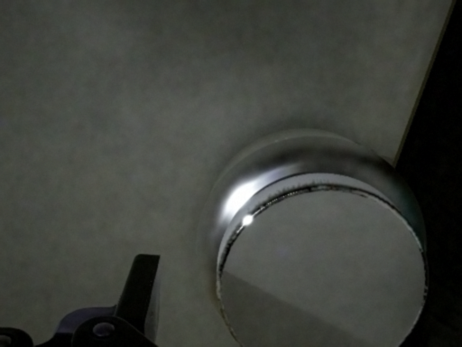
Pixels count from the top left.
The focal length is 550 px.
The approach-axis offset between the TCP and the spot at (199, 286) is 6 cm.
The spot at (446, 248) is located 18 cm from the end effector's fingertips.
Reaching the spot at (77, 277) means the fingers travel 9 cm to the left, 3 cm down and 6 cm forward.
The side-to-side move that centers the gripper on the spot at (199, 286) is 4 cm to the left.
